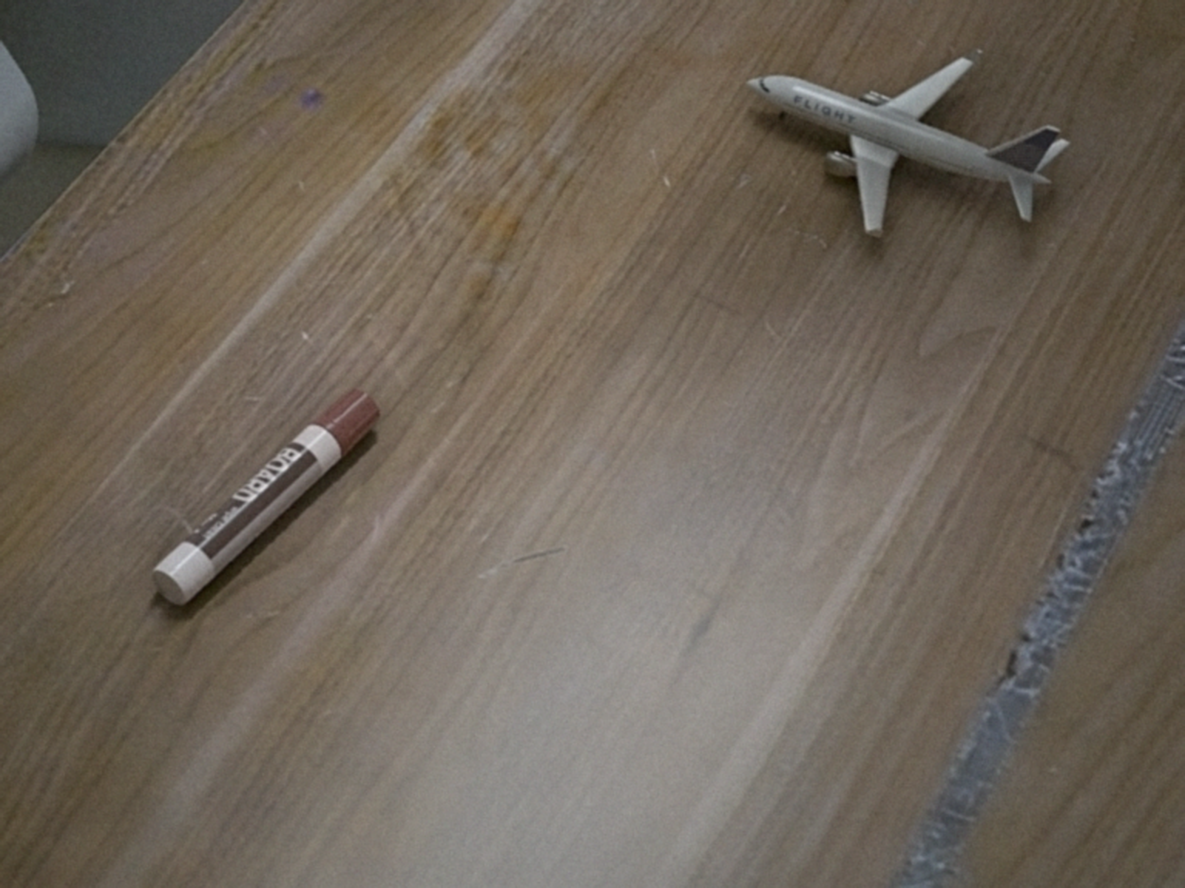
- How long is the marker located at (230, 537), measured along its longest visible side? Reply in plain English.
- The longest measurement of the marker located at (230, 537) is around 0.3 feet.
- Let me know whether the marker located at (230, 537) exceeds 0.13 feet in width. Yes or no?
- no
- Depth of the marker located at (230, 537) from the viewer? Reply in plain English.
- The range from the camera to the marker located at (230, 537) is 4.0 feet.
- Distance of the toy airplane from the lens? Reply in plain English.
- The toy airplane sits 4.5 feet from the camera.
